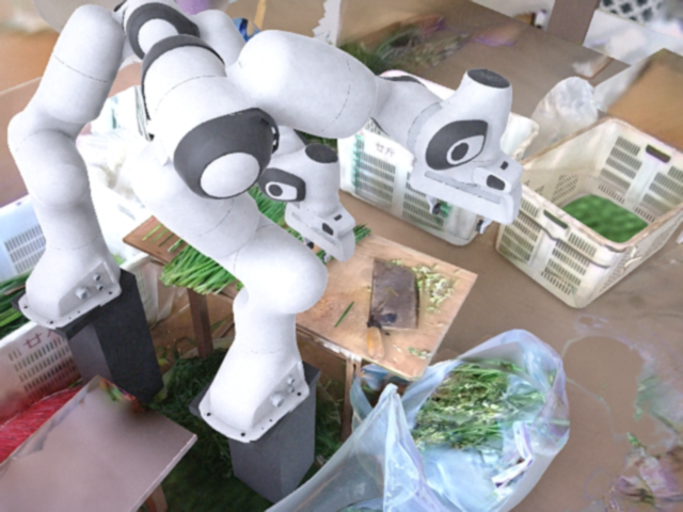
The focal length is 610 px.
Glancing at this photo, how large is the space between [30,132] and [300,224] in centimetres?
59.1

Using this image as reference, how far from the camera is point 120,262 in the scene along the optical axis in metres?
1.990

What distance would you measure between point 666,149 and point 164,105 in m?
2.127

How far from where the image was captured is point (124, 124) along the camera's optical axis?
86.56 inches

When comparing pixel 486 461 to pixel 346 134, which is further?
pixel 486 461

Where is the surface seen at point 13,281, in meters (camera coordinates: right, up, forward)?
(-1.036, -0.079, 1.918)

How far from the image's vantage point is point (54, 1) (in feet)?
6.670

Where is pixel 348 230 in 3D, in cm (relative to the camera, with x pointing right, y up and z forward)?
(1.5, 5.6, 135.3)

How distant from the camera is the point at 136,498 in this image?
4.072 feet

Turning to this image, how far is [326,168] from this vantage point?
4.135 feet

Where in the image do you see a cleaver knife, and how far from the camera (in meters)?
[398,297], 1.403 meters

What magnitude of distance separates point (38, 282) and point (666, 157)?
2135mm

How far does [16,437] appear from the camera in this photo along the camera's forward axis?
1512 mm

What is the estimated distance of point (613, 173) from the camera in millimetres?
2454

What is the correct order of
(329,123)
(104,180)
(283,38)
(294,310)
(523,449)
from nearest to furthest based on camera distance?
(283,38) → (329,123) → (294,310) → (523,449) → (104,180)

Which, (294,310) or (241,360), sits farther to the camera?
(241,360)

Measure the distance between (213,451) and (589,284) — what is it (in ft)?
4.263

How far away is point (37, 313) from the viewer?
1300 millimetres
